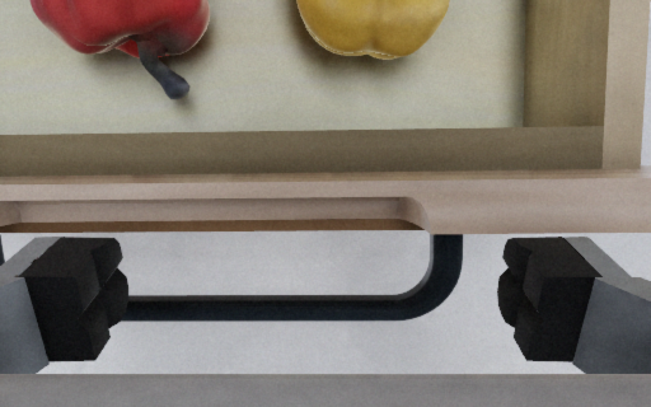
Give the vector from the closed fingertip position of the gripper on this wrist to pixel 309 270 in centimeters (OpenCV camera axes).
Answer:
(-0.7, 2.9, 20.1)

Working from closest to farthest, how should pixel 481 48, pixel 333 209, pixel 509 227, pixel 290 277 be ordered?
pixel 509 227 < pixel 333 209 < pixel 481 48 < pixel 290 277

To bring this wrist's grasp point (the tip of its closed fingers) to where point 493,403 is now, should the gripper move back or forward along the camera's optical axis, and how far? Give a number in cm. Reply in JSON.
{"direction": "back", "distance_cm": 5.7}

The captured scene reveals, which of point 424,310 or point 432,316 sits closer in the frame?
point 424,310

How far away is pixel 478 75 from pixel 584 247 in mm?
149

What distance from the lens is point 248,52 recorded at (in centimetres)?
22.0

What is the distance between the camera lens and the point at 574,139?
158mm

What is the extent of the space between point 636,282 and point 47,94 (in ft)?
0.79

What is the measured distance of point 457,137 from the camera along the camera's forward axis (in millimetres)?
158

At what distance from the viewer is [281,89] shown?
0.728 ft

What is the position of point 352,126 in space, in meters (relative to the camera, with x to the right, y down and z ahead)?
(0.013, -0.036, 0.224)

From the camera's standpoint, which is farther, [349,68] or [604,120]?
[349,68]

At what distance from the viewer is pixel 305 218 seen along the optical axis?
0.15 metres

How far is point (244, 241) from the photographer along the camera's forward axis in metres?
0.30

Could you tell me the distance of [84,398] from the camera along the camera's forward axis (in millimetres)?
44

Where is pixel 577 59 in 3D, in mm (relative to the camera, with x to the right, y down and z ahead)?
(90, -51, 172)

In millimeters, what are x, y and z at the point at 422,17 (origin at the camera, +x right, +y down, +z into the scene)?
(33, -64, 166)

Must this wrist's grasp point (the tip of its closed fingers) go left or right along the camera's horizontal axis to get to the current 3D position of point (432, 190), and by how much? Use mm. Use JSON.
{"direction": "right", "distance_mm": 31}

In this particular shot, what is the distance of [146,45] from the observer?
0.621 feet

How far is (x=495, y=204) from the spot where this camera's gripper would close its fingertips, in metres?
0.06

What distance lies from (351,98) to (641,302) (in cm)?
16.6

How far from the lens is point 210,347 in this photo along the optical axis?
310mm

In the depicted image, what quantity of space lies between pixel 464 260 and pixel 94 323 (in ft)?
0.81

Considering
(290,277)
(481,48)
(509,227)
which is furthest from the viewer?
(290,277)

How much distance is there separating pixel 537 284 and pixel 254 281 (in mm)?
238

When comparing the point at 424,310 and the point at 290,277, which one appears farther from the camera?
the point at 290,277

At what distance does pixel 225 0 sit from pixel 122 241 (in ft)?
0.54
